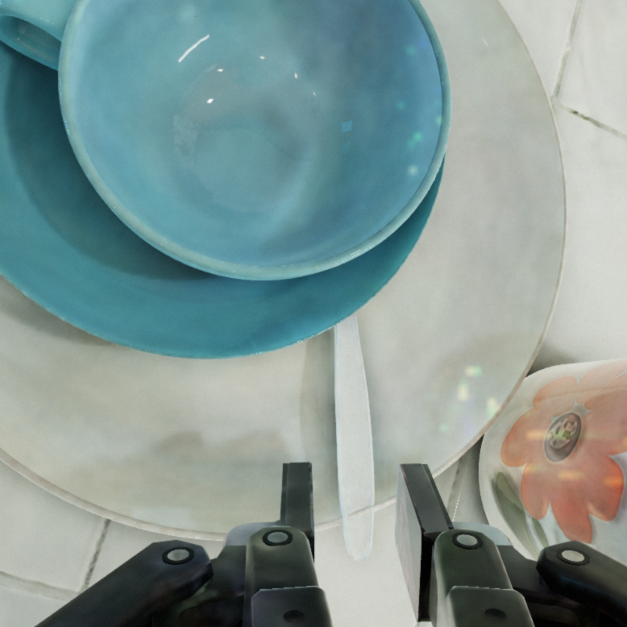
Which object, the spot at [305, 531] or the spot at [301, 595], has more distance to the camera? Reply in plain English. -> Of the spot at [305, 531] and the spot at [301, 595], the one farther from the camera is the spot at [305, 531].
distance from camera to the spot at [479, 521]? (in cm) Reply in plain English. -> The scene depth at the spot at [479, 521] is 26.2 cm.
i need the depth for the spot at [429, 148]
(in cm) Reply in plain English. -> From where the picture was taken, the spot at [429, 148] is about 19.8 cm away.
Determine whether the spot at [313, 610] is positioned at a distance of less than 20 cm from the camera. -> yes
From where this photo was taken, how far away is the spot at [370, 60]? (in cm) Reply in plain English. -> Looking through the camera, the spot at [370, 60] is about 22.2 cm away.
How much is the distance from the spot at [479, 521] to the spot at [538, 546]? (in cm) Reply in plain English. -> Straight-line distance, the spot at [479, 521] to the spot at [538, 546]: 3.2 cm.
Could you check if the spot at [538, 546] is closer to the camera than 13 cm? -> no
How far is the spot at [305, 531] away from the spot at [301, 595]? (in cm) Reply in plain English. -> Taking depth into account, the spot at [305, 531] and the spot at [301, 595] are 3.3 cm apart.
